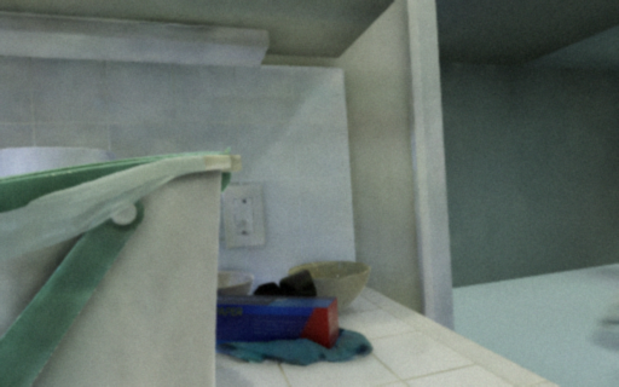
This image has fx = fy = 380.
The distance from the teal towel seen at (260, 351) to the wax paper box seen at (281, 319) is 0.04 meters.
Between the spot at (166, 186) and the wax paper box seen at (281, 319), the nearer to the camera turns out to be the spot at (166, 186).
The teal towel seen at (260, 351) has a depth from the camera of 0.46 meters.
Of the two, the spot at (314, 149) and the spot at (180, 220), the one nearest the camera is the spot at (180, 220).
The front-to-back separation from the spot at (114, 341) back to the spot at (187, 82) is 0.47 meters.
From the lens, the spot at (260, 346) is about 0.47 meters away.
